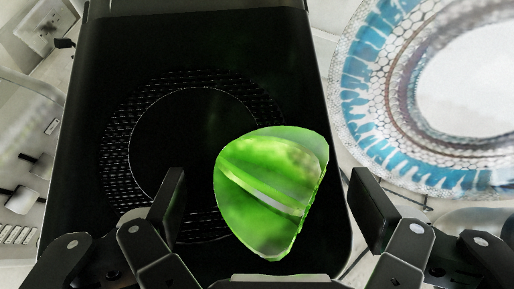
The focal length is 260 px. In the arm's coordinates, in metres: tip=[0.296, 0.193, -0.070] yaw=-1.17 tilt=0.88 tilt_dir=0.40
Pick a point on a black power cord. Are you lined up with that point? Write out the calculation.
Black power cord: at (344, 275)
Going straight down, the gripper lands at: (267, 172)
Gap right in the picture ≈ 0.131 m
Gap up in the picture ≈ -0.085 m
Picture right, in the arm's axes = (cos(yaw), sin(yaw)) = (cos(-1.17), sin(-1.17)) = (0.390, -0.921)
Picture up, in the arm's axes = (-sin(yaw), cos(yaw)) = (0.921, 0.390)
Move = gap right · picture right + gap up · picture up = 0.131 · (0.390, -0.921) + (-0.085) · (0.921, 0.390) = (-0.027, -0.154) m
Target = tip + move = (0.296, 0.193) + (-0.027, -0.154) = (0.269, 0.039) m
Distance to move = √((-0.027)² + (-0.154)²) = 0.156 m
Lined up (within 0.02 m)? 0.156 ≥ 0.02, so no
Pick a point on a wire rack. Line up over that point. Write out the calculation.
Wire rack: at (425, 206)
Going straight down, the gripper lands at: (267, 172)
Gap right in the picture ≈ 0.287 m
Gap up in the picture ≈ 0.022 m, after correcting for the viewing angle (in raw pixels, the point is below the landing spot)
Picture right, in the arm's axes = (cos(yaw), sin(yaw)) = (cos(-1.17), sin(-1.17)) = (0.390, -0.921)
Picture up, in the arm's axes = (-sin(yaw), cos(yaw)) = (0.921, 0.390)
Move = gap right · picture right + gap up · picture up = 0.287 · (0.390, -0.921) + 0.022 · (0.921, 0.390) = (0.132, -0.256) m
Target = tip + move = (0.296, 0.193) + (0.132, -0.256) = (0.428, -0.063) m
Distance to move = √(0.132² + (-0.256)²) = 0.288 m
Lined up before the move (within 0.02 m)? 0.288 ≥ 0.02, so no
